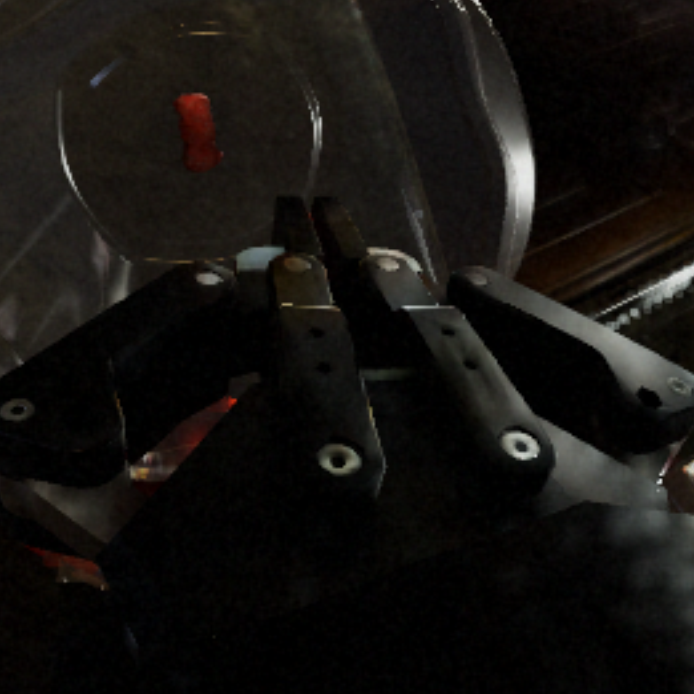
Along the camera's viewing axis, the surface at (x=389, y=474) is 0.085 m out.
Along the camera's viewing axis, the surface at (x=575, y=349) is 0.117 m out.
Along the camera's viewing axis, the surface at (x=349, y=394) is 0.088 m out.
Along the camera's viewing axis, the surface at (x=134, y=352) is 0.097 m out.
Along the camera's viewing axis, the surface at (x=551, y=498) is 0.085 m out.
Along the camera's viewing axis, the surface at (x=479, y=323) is 0.130 m out.
